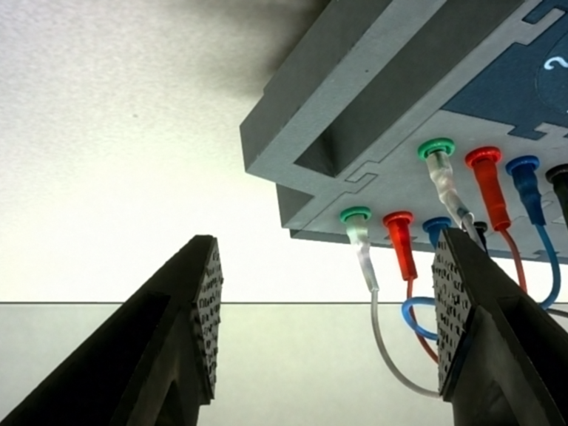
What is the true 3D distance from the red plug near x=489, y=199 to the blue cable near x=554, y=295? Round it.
4 centimeters

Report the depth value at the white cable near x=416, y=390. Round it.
28 centimeters

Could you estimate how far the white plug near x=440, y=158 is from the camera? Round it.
26 centimeters

